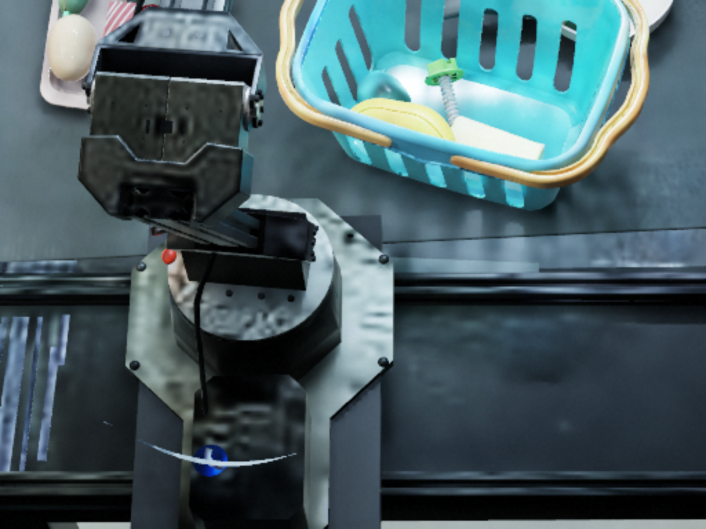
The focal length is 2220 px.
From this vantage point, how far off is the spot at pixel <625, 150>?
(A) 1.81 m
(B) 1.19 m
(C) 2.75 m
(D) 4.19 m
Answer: (A)
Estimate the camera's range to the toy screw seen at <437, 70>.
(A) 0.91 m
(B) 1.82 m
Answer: (B)
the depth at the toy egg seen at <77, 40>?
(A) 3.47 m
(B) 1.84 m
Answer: (B)
